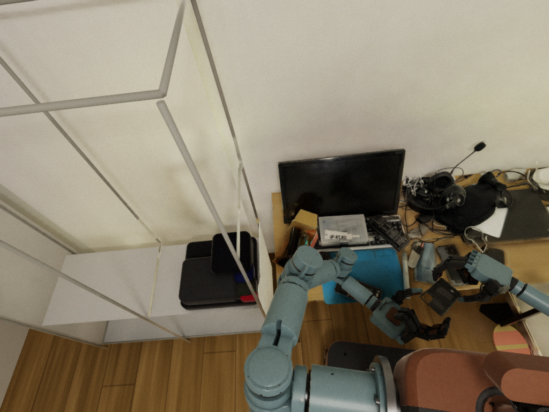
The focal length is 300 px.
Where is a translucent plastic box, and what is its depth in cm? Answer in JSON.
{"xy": [348, 221], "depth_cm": 122.5}
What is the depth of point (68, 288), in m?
1.465
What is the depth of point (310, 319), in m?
1.810
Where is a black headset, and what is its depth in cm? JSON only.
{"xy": [457, 193], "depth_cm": 118.5}
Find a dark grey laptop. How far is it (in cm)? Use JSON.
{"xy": [521, 212], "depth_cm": 119.9}
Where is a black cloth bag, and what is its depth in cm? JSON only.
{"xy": [453, 220], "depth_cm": 118.2}
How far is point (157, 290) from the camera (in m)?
1.418
